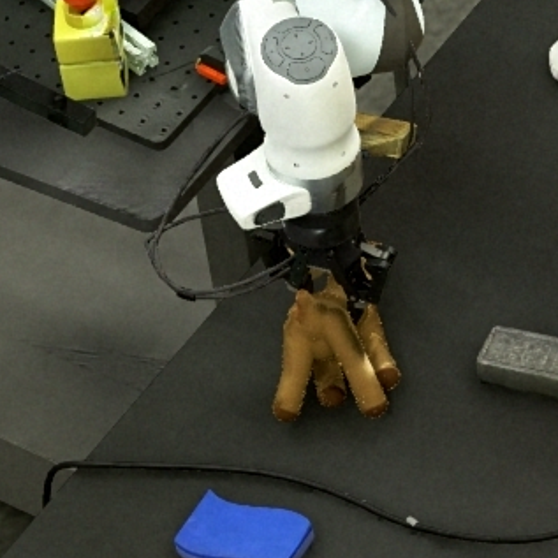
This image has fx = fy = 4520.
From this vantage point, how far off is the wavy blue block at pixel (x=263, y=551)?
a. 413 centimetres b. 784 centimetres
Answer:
a
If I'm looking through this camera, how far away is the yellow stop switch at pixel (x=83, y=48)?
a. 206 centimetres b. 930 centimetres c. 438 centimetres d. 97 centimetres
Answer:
c
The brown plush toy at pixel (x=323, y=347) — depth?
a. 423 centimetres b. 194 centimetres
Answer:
a
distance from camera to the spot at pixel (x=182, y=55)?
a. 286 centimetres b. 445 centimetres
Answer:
b
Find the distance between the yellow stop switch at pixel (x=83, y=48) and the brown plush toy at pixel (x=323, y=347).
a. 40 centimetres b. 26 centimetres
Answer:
a
